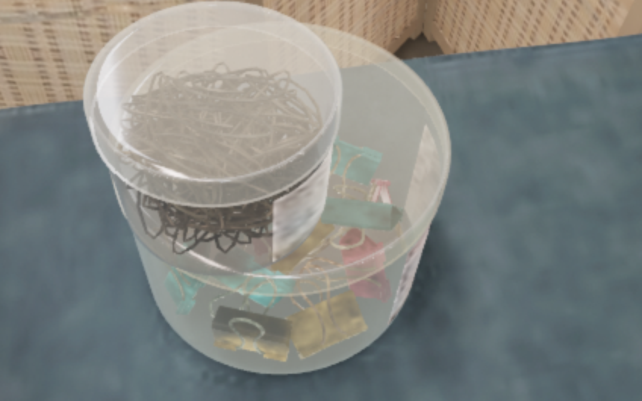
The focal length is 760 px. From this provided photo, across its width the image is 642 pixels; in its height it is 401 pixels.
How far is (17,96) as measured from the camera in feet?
3.49

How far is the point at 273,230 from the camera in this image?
0.19 m

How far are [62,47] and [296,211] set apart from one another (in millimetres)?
889

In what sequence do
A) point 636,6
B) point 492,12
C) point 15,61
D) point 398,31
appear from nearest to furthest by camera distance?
point 636,6 < point 15,61 < point 492,12 < point 398,31

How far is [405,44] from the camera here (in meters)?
1.46

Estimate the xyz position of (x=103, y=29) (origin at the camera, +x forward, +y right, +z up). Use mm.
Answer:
(961, -274, 216)

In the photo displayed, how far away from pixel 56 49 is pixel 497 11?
0.66 meters

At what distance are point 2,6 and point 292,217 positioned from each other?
87.5cm

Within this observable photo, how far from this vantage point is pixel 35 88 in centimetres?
105.1

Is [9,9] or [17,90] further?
[17,90]

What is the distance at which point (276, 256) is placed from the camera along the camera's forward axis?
0.650 feet

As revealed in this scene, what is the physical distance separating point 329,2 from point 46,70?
0.40 metres

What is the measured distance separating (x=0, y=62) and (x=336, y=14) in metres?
0.48

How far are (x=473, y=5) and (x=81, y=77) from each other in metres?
0.64

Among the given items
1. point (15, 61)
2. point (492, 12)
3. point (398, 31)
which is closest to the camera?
point (15, 61)

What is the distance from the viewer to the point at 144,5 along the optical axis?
0.93m

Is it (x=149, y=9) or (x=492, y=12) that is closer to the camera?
(x=149, y=9)

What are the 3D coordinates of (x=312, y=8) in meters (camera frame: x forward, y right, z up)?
(1.066, -0.012, 0.271)

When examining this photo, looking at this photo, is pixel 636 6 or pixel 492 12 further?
pixel 492 12

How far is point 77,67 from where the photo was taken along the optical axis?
40.00 inches

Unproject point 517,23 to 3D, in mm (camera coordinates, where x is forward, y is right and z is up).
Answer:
(1147, 298, 269)

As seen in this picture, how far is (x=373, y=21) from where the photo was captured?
1.26m

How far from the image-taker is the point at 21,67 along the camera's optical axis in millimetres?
1019
